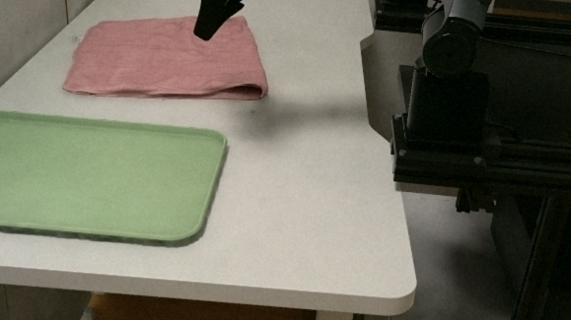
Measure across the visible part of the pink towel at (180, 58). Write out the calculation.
True size ≈ 32.8 cm
Endpoints: (71, 58), (260, 58)
Apparent size = 260 − 71 = 189 px
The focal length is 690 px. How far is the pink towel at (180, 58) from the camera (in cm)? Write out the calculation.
Distance = focal length × true size ÷ apparent size = 690 × 32.8 ÷ 189 = 119.7 cm
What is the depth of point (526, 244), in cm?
128.0
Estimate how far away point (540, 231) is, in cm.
100.9
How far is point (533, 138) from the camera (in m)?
1.022
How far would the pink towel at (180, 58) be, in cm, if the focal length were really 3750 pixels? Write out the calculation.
Distance = focal length × true size ÷ apparent size = 3750 × 32.8 ÷ 189 = 650.8 cm
